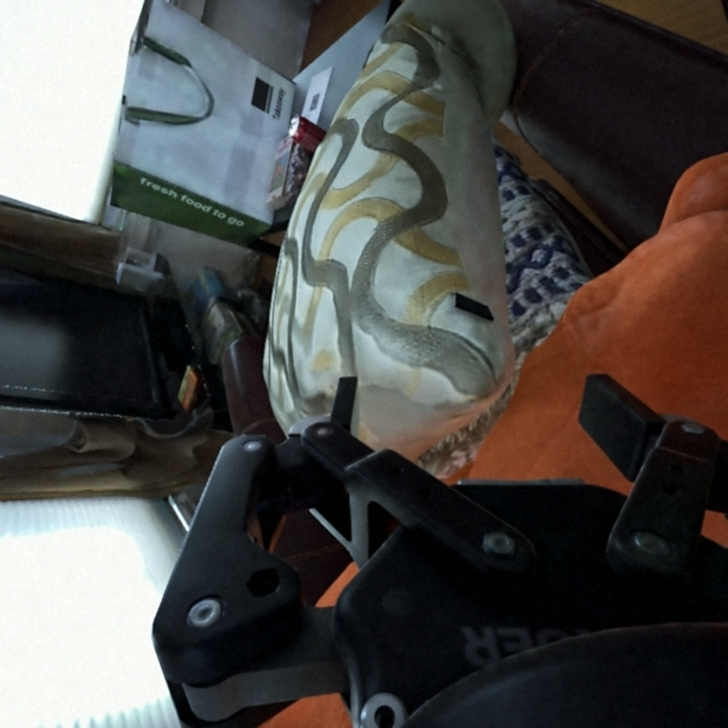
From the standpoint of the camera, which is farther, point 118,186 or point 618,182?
point 118,186

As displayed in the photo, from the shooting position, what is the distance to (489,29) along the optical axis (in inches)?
16.81

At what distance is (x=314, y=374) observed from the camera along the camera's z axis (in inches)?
13.87

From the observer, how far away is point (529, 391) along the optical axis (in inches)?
10.72

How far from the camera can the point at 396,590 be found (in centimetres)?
7.1

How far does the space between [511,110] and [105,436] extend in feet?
4.276

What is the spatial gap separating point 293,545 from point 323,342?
47.5 cm

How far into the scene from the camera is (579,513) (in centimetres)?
8.7

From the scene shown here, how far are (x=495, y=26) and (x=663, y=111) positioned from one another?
204 mm

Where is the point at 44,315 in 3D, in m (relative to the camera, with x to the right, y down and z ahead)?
(-1.240, -0.189, 1.595)

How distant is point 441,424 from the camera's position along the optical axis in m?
0.273

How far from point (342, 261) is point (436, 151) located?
133mm

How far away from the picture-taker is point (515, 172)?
51.5 cm

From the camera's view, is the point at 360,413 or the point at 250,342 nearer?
the point at 360,413

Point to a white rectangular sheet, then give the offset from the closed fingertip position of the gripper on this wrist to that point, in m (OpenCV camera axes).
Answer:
[318,97], offset (-0.180, -0.830, 1.098)

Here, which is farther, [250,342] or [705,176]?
[250,342]

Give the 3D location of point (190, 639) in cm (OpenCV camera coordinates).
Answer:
(-2.6, 4.2, 6.2)

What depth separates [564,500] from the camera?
0.297ft
